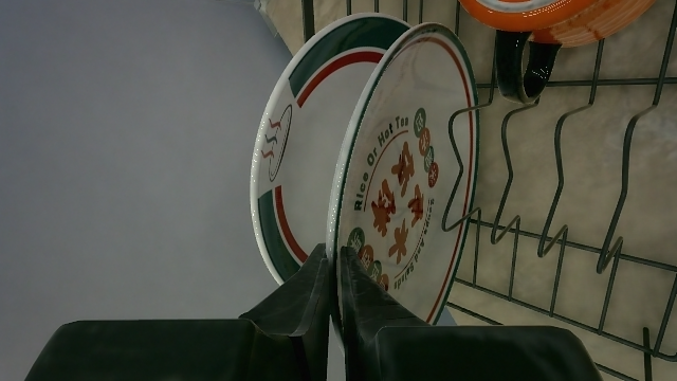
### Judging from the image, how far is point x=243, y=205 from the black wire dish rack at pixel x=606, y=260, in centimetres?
~26.6cm

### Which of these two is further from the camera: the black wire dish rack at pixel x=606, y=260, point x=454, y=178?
Point x=454, y=178

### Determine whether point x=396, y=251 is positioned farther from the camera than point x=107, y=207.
No

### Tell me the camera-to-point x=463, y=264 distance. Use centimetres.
~32.9cm

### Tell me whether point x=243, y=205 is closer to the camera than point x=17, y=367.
No

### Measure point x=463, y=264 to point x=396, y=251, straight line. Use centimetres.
~14.3cm

